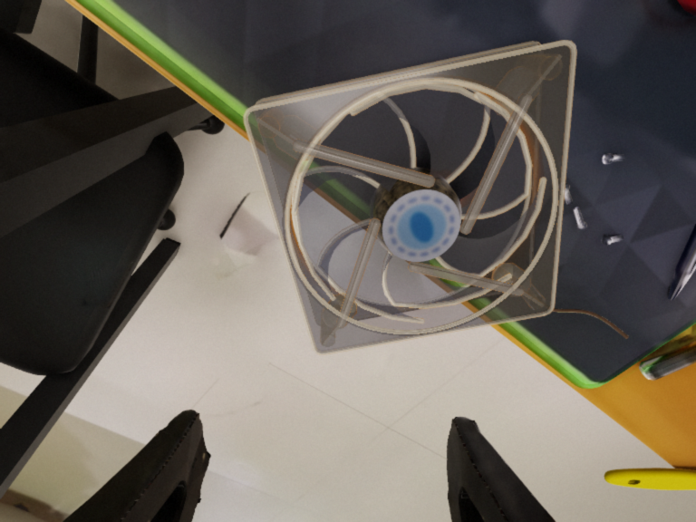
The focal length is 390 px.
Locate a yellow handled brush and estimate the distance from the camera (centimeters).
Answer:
[663,482], 30.6 centimeters

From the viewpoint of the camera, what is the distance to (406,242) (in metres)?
0.170

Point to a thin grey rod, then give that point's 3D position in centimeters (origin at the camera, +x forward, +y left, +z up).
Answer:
(681, 267), at (20.9, -18.0, -0.4)

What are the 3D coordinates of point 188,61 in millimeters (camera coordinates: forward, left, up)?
(154, 64, 80)

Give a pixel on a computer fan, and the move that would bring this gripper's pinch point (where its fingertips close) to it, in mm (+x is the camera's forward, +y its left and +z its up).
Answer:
[352,224], offset (77, -8, 58)

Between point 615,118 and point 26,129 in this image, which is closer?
point 615,118

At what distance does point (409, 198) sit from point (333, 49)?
66 mm

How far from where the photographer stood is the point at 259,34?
151mm

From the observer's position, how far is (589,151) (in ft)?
0.589

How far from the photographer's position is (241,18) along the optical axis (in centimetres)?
14.8

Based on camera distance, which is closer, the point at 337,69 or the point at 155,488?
the point at 155,488

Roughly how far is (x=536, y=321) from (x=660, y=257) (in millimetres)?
71

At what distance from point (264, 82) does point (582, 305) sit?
0.676 ft

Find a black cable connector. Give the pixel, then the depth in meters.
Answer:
(652, 364), 0.237 meters

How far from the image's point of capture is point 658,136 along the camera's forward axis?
0.178 metres

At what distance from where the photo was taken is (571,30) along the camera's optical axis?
0.155 m

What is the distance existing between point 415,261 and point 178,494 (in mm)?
124

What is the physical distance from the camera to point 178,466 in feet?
0.262

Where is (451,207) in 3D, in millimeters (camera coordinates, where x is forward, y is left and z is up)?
(163, -44, 22)

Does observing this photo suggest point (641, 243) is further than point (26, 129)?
No

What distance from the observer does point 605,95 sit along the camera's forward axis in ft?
0.551
